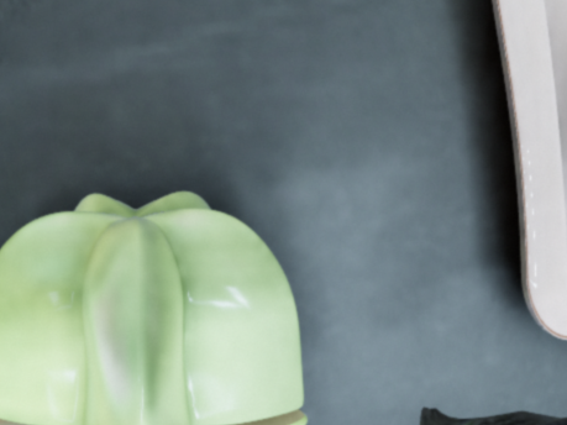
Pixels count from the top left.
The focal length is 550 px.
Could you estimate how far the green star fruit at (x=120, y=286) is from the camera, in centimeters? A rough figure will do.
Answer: The depth is 6 cm.
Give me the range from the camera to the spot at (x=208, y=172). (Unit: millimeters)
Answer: 101 mm.
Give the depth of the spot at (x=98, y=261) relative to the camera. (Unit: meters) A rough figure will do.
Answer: The camera is 0.06 m from the spot at (x=98, y=261).
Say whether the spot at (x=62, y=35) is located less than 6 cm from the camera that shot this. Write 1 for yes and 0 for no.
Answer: 0
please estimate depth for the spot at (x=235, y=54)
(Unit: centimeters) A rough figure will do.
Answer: The camera is 10 cm from the spot at (x=235, y=54).
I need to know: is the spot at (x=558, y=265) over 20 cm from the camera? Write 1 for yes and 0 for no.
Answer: 0
